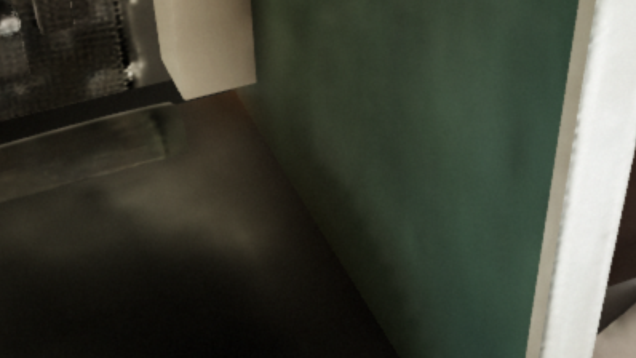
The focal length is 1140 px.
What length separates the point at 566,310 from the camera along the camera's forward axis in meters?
0.16

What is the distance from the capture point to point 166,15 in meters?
0.28

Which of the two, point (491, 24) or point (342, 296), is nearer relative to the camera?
point (491, 24)

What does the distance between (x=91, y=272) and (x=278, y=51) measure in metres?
0.07

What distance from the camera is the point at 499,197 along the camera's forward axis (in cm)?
17.6

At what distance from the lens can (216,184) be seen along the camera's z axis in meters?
0.29

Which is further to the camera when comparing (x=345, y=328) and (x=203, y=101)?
(x=203, y=101)

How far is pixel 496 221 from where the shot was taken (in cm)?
17.9

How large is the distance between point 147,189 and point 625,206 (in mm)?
304

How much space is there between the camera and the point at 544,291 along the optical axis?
0.15 m

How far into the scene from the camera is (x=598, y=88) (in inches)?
5.22

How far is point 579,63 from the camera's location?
131 mm

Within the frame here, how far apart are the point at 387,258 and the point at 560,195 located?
9.3cm

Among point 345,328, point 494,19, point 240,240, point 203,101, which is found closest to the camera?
point 494,19

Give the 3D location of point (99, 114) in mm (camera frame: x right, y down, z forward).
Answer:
(-61, -18, 319)

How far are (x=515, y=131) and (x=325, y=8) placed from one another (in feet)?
0.24

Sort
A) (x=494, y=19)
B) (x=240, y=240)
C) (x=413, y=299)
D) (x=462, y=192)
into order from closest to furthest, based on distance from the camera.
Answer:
(x=494, y=19)
(x=462, y=192)
(x=413, y=299)
(x=240, y=240)

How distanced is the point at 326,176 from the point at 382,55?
0.06 meters

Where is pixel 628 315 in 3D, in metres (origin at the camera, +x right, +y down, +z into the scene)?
(0.132, 0.058, 0.482)

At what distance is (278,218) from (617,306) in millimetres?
246

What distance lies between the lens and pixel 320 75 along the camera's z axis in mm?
243

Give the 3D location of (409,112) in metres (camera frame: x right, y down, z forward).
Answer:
(0.016, -0.012, 0.201)
